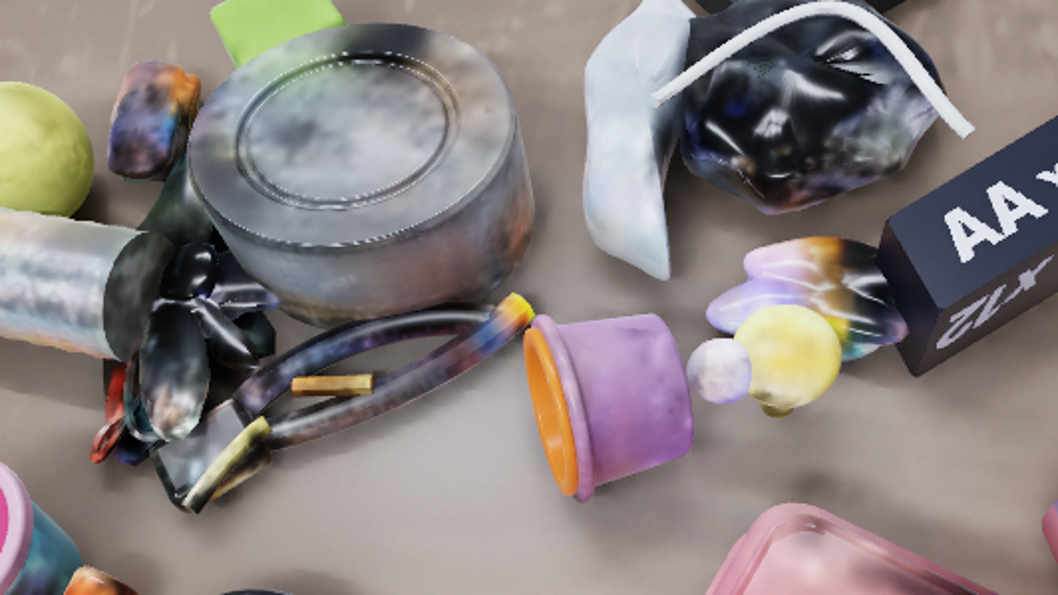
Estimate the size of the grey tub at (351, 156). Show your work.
True span ≈ 12.9 cm
Edges: (199, 202), (522, 142)
Apparent span = sqrt((522 - 199)^2 + (202 - 142)^2) = 329 px
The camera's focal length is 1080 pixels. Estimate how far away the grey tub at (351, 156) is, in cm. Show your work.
Depth = focal length * true span / apparent span = 1080 * 12.9 / 329 = 42.3 cm
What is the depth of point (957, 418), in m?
0.385
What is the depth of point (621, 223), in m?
0.415
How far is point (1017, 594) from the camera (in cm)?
35.4
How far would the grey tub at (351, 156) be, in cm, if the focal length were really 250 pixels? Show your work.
Depth = focal length * true span / apparent span = 250 * 12.9 / 329 = 9.8 cm
